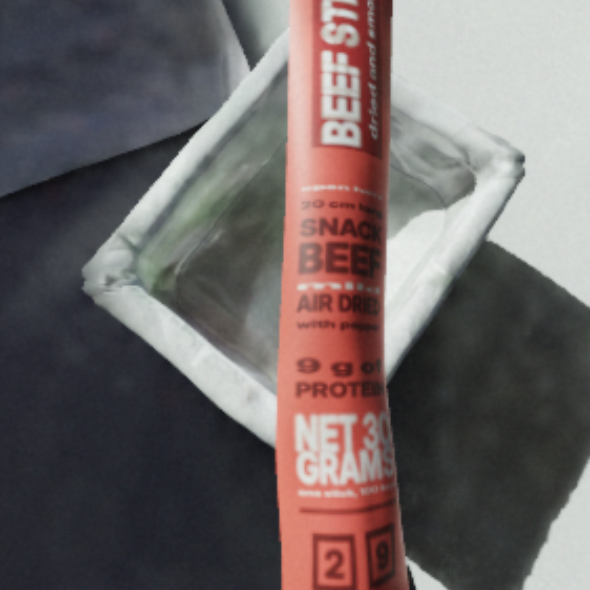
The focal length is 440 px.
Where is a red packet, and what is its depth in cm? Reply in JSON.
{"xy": [345, 572], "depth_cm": 8.1}
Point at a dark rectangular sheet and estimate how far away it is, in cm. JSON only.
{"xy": [171, 30], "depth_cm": 33.8}
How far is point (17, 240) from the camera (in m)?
0.298
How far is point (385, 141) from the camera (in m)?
0.117
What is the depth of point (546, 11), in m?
0.352
